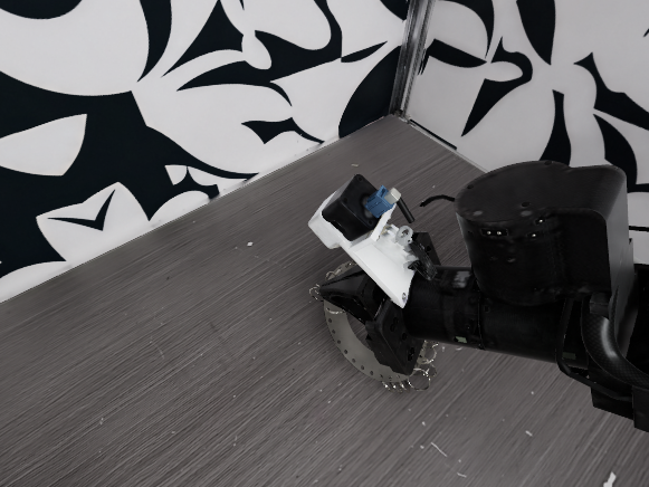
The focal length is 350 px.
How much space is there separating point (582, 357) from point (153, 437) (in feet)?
1.20

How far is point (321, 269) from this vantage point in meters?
0.47

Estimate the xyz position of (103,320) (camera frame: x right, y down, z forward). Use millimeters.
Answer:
(-271, 94, 411)

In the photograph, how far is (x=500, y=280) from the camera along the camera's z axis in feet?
0.63

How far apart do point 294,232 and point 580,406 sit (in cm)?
38.5

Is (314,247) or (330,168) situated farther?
(330,168)

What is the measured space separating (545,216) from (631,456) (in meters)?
0.34

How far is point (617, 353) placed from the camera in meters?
0.17

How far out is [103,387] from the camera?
363mm

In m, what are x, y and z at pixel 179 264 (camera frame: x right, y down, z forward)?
(-0.199, 0.029, 0.466)

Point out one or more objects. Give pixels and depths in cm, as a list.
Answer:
- keyring (354, 351): 34.8 cm

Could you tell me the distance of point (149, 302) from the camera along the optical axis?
0.43 metres

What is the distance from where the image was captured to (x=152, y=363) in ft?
1.25

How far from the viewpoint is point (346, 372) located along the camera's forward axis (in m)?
0.38

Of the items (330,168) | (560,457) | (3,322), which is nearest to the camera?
(560,457)

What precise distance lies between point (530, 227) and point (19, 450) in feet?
1.55

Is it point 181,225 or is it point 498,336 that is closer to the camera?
point 498,336

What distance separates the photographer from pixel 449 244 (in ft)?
1.65
